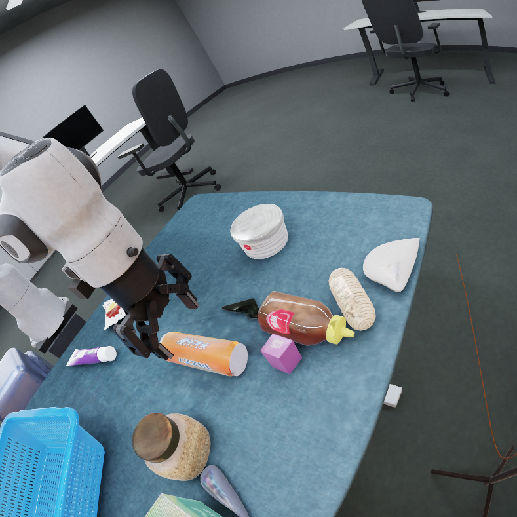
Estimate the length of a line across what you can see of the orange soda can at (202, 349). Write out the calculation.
Real size ≈ 5.2 cm
Edges: (200, 369), (205, 336)
Size in pixels = √((205 - 200)² + (369 - 336)²) = 33 px
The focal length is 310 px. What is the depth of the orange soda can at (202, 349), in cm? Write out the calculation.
Depth = focal length · real size / size in pixels = 310 · 5.2 / 33 = 48.8 cm
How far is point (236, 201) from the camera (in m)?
0.820
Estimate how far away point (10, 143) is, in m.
0.359
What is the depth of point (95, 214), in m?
0.308
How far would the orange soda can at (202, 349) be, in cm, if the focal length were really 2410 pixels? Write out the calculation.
Depth = focal length · real size / size in pixels = 2410 · 5.2 / 33 = 379.8 cm
